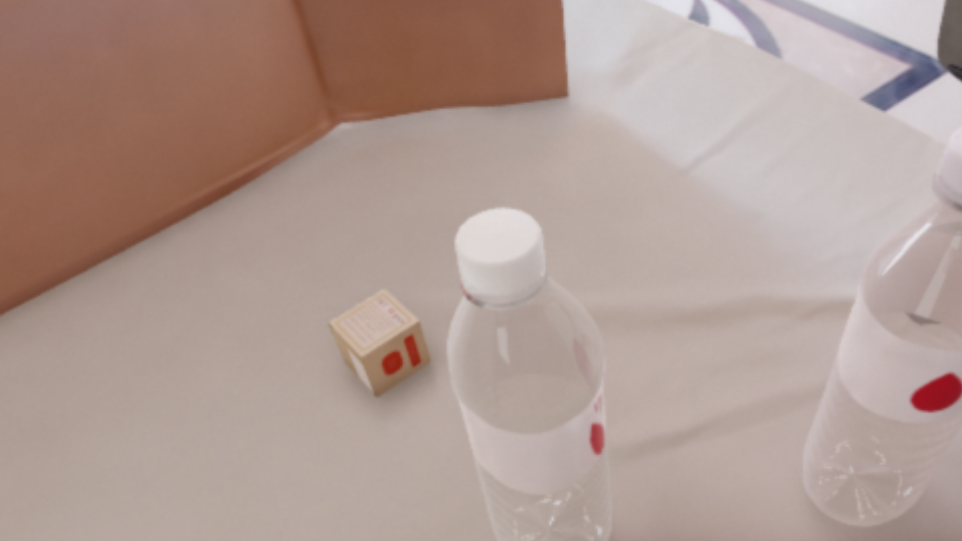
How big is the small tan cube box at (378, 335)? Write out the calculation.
True span ≈ 5.7 cm
Edge pixels: (358, 305), (406, 378)
Span in the image = √((406 − 358)² + (378 − 305)²) = 87 px
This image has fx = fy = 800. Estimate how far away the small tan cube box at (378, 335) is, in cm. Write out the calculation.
Distance = focal length × true span / span in the image = 800 × 5.7 / 87 = 52.4 cm
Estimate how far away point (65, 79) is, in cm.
56.4
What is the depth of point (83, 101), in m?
0.580
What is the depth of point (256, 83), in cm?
66.2
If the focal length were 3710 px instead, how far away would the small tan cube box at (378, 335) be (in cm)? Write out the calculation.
Distance = focal length × true span / span in the image = 3710 × 5.7 / 87 = 243.1 cm
